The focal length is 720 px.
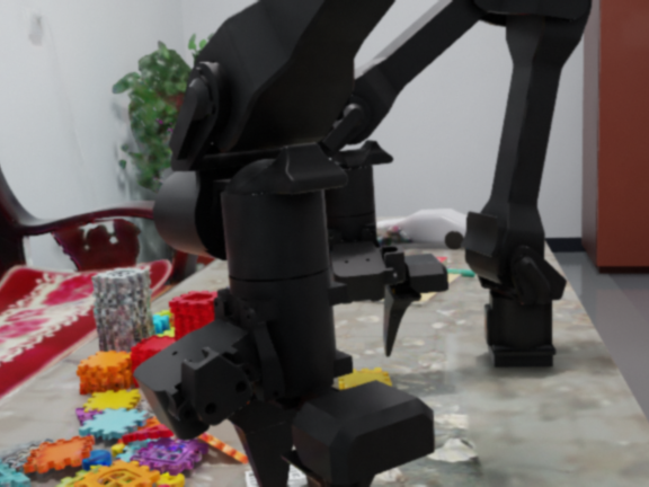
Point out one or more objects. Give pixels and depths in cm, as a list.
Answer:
- gray notched tower (129, 275): 83.6 cm

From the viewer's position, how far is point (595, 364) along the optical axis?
799mm

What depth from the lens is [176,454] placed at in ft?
1.987

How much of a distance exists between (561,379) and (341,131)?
346 millimetres

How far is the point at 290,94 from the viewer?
1.154 ft

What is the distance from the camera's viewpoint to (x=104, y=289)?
2.734 ft

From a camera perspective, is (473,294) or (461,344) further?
(473,294)

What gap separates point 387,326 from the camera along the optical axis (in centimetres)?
75.4

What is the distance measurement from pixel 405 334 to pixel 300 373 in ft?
1.846

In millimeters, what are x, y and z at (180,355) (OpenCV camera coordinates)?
(-76, 59, 380)

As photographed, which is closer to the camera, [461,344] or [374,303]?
[461,344]

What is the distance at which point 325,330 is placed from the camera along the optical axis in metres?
0.394

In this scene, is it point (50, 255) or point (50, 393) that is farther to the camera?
point (50, 255)

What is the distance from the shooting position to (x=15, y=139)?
7.458 feet

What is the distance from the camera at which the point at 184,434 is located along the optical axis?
14.17 inches

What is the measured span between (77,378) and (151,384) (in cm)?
52.0

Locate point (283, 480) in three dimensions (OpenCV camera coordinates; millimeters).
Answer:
(-26, 150, 457)

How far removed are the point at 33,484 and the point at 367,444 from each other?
0.383 m
